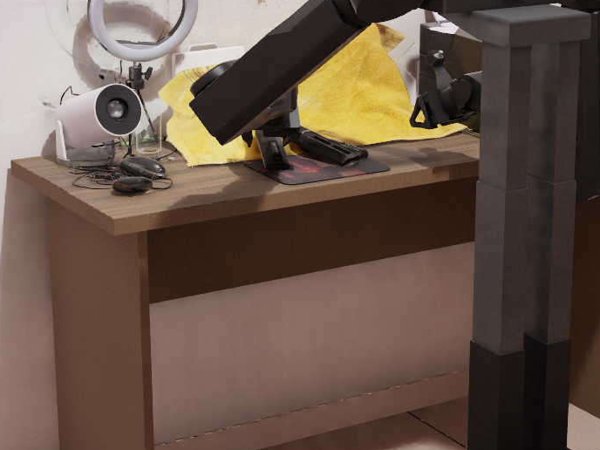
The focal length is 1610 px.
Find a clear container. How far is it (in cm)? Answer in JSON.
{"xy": [153, 120], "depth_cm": 314.7}
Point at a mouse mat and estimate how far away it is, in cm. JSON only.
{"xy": [318, 169], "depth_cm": 305.4}
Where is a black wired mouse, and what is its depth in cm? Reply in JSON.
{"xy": [153, 170], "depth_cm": 297.1}
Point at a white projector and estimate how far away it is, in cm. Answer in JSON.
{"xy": [82, 126], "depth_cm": 300.0}
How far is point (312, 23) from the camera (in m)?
2.446
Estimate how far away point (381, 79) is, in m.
3.391
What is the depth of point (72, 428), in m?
3.209
